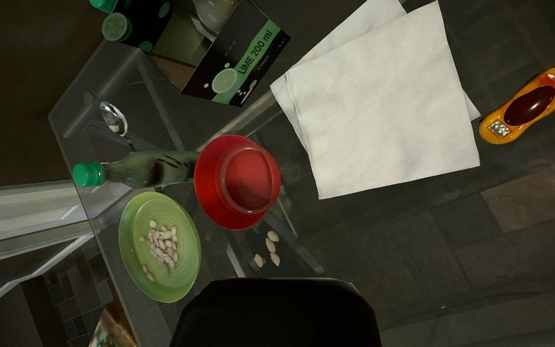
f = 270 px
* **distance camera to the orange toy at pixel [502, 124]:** 0.236 m
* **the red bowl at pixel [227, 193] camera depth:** 0.388 m
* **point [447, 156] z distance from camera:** 0.264 m
